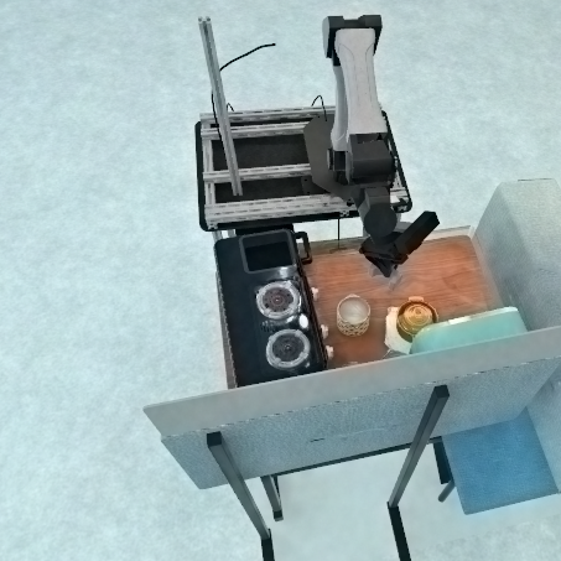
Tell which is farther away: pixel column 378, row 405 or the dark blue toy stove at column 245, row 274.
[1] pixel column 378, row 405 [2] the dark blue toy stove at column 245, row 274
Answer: 2
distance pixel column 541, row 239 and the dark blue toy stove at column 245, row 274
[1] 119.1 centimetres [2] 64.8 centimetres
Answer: 2
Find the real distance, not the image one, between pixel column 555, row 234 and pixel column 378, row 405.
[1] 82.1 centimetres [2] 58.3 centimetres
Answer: 2
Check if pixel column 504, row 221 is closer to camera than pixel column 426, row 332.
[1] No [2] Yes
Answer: 1
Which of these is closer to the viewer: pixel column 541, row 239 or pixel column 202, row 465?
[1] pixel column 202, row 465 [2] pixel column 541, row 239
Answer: 1
